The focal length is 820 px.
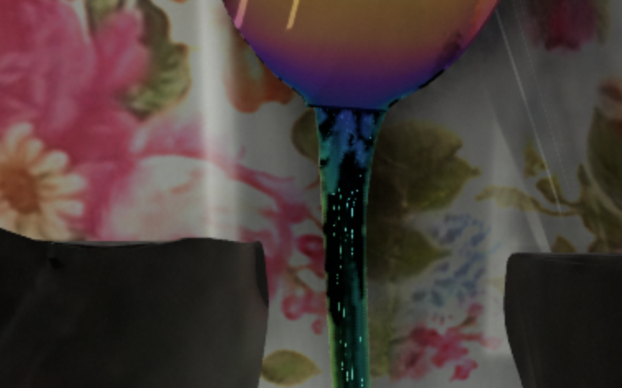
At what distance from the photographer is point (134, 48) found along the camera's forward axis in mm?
113

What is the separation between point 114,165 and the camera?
11.9cm

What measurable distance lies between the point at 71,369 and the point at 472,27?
60 millimetres

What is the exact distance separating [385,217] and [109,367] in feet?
0.21

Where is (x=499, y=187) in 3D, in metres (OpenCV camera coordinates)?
(0.027, -0.001, 0.115)

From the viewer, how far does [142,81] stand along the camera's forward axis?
11.5 cm

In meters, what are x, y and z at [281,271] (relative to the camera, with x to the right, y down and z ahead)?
(-0.004, 0.011, 0.122)

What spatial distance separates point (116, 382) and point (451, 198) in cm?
6.7

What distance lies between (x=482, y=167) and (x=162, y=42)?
0.05 metres

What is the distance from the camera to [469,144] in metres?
0.11

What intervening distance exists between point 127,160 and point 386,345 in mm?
46

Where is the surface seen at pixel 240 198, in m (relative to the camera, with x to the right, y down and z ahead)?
(-0.010, 0.001, 0.119)

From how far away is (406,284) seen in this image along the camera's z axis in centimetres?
12.0

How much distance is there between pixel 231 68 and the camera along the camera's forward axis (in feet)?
0.37

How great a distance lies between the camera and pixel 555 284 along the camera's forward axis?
0.08 meters

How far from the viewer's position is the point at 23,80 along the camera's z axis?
4.58 inches

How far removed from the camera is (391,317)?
0.12m
